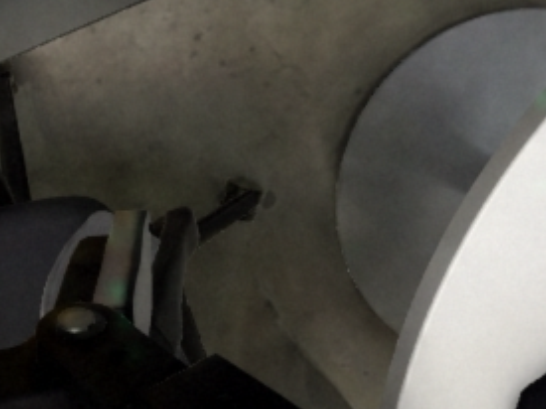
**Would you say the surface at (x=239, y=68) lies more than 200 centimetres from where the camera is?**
no

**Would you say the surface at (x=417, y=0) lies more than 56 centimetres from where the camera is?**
yes

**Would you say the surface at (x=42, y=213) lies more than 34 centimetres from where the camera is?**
yes

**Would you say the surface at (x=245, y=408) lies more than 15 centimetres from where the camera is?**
no

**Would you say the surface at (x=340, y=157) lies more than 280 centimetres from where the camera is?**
no

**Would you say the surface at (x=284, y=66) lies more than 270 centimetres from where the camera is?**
no

